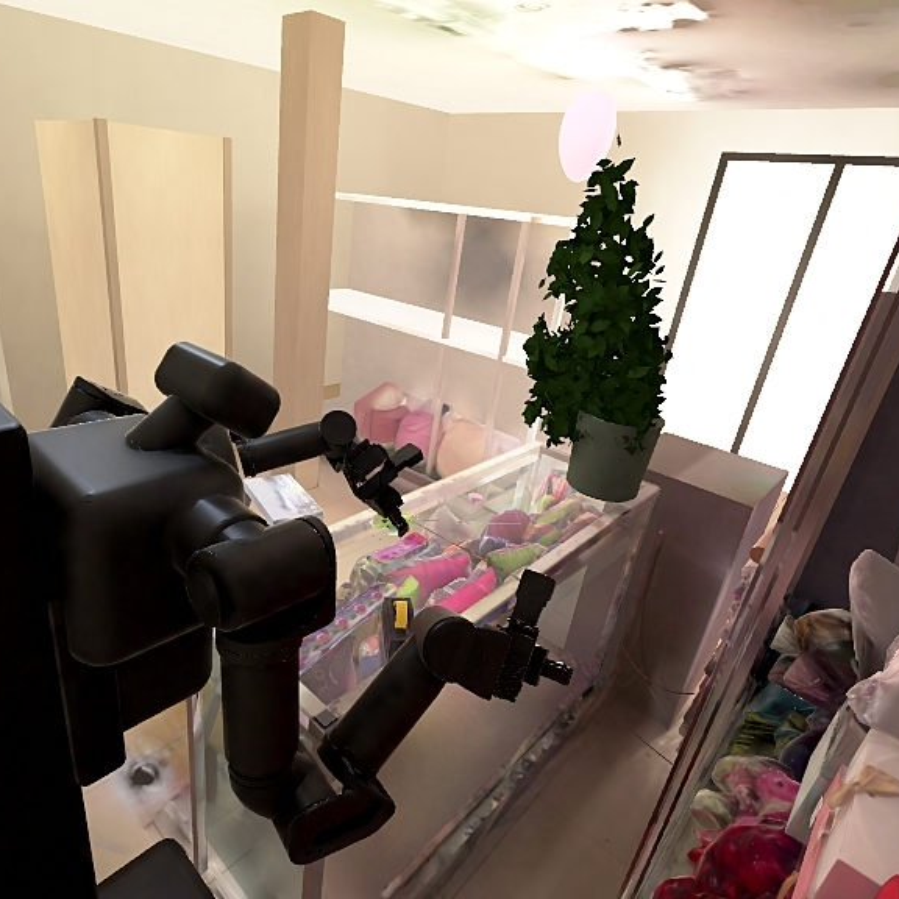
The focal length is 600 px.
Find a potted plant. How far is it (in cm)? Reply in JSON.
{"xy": [578, 400], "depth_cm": 171.4}
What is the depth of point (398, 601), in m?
1.138
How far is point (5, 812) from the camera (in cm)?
68.6
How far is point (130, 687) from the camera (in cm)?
73.0
